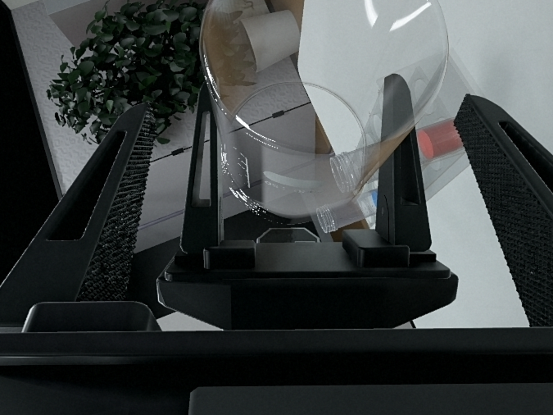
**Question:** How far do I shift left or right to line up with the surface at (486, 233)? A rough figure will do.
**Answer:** Right 19 cm

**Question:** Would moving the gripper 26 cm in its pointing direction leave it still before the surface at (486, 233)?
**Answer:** Nope

